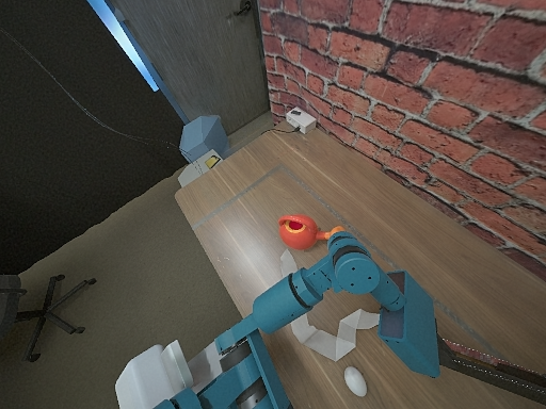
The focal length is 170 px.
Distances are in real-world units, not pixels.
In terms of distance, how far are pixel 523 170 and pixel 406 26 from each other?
413 millimetres

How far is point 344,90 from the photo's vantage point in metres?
0.585

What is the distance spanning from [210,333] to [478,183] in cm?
165.0

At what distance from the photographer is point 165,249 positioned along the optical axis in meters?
1.602

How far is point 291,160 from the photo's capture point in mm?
770

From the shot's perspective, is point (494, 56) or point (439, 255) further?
point (439, 255)

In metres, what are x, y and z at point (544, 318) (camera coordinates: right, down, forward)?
(0.703, 0.297, 0.440)

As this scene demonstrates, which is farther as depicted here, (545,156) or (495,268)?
(495,268)

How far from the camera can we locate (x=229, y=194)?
735 mm

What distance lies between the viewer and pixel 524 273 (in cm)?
48.6

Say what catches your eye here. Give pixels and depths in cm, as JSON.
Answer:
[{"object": "white power strip box", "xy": [296, 114], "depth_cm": 82.6}, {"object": "white egg", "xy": [352, 374], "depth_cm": 41.6}, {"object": "blue faceted container", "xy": [206, 141], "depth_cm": 174.8}, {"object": "white folded strip", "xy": [335, 345], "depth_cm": 47.1}]

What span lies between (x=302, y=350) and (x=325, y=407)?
120 mm

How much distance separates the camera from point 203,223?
69.2 cm

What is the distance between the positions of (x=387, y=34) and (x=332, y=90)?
0.221 m

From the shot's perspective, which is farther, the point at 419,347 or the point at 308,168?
the point at 308,168

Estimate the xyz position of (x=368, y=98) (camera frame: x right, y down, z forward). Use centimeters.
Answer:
(30.4, -33.8, 54.2)

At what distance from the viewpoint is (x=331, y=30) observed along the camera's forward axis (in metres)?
0.504

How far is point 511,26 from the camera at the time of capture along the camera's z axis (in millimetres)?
286
